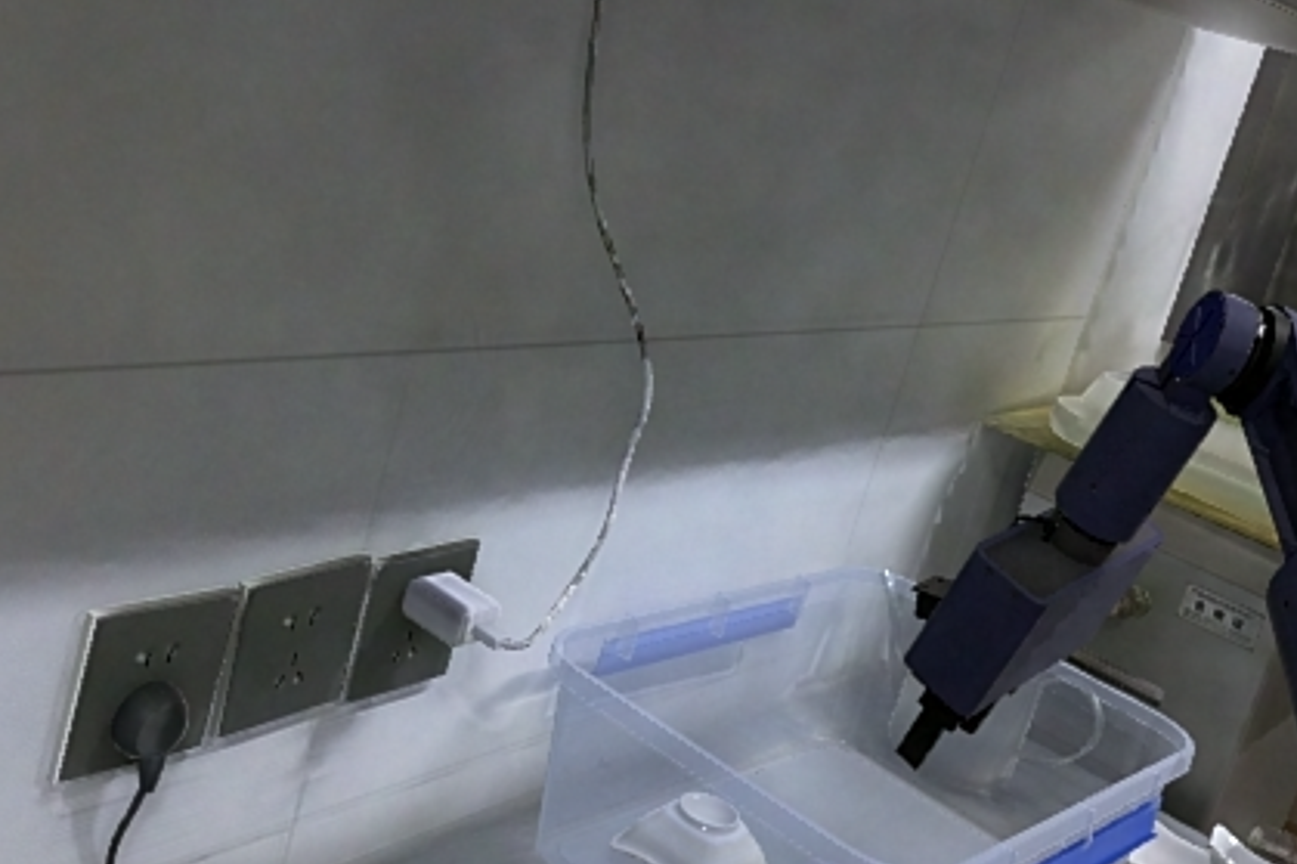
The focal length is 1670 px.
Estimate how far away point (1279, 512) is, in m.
0.75
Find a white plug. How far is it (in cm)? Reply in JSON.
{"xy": [441, 596], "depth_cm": 91.0}
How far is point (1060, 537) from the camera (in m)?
0.88
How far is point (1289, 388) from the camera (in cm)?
79.1
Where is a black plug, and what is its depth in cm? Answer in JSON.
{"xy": [165, 716], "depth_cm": 78.7}
